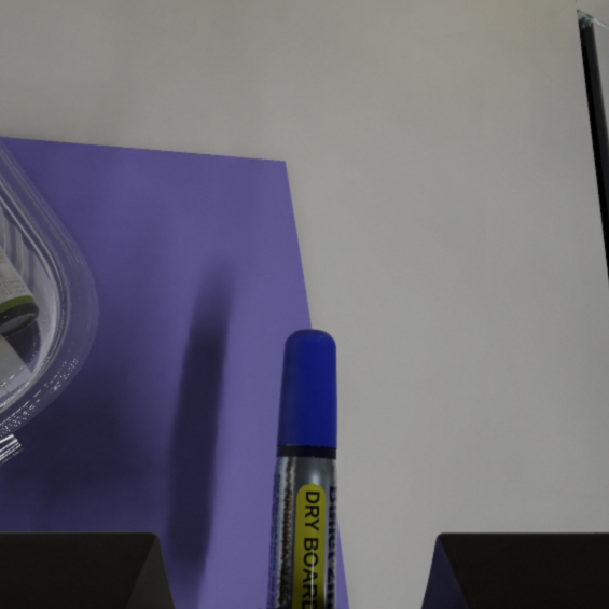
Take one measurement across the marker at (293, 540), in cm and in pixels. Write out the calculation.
Physical size ≈ 1.8 cm
Opposite edges: (269, 540), (336, 542)
Size in the image = √((336 − 269)² + (542 − 540)²) = 67 px
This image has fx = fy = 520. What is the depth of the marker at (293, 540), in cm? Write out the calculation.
Depth = focal length × physical size ÷ size in the image = 520 × 1.8 ÷ 67 = 14.0 cm
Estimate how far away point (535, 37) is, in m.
0.43
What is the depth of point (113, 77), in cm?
27.6
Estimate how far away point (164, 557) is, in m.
0.21
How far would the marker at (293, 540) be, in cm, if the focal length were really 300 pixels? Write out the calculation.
Depth = focal length × physical size ÷ size in the image = 300 × 1.8 ÷ 67 = 8.1 cm
